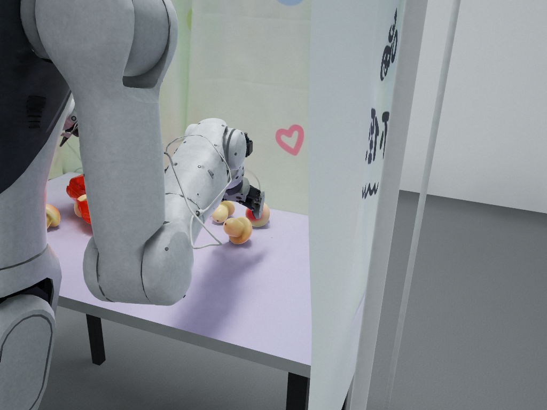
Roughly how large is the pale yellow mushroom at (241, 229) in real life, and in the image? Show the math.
Actual size ≈ 6.4 cm
Edge pixels: (225, 232), (252, 228)
Size in the image = √((252 − 225)² + (232 − 228)²) = 27 px
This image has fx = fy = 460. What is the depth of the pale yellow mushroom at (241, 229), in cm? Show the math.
Depth = focal length × actual size / size in the image = 460 × 6.4 / 27 = 109.0 cm
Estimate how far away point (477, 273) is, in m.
2.526
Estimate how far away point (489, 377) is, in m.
1.784
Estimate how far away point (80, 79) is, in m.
0.488
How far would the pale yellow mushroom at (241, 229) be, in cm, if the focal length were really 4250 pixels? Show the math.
Depth = focal length × actual size / size in the image = 4250 × 6.4 / 27 = 1007.4 cm
